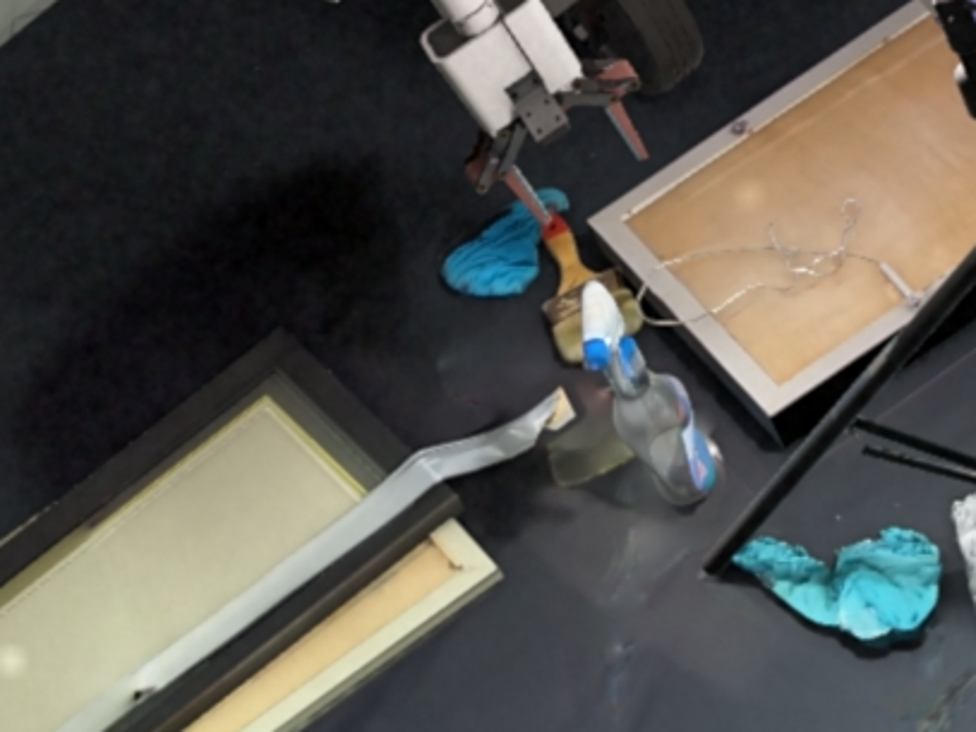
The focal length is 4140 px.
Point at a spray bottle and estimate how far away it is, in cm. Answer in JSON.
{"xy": [648, 421], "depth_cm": 307.5}
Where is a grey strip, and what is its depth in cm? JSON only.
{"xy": [274, 582], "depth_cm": 321.7}
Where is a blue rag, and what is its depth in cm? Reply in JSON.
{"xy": [862, 591], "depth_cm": 297.6}
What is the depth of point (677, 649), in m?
3.039
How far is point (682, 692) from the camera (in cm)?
301.1
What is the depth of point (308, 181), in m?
3.540
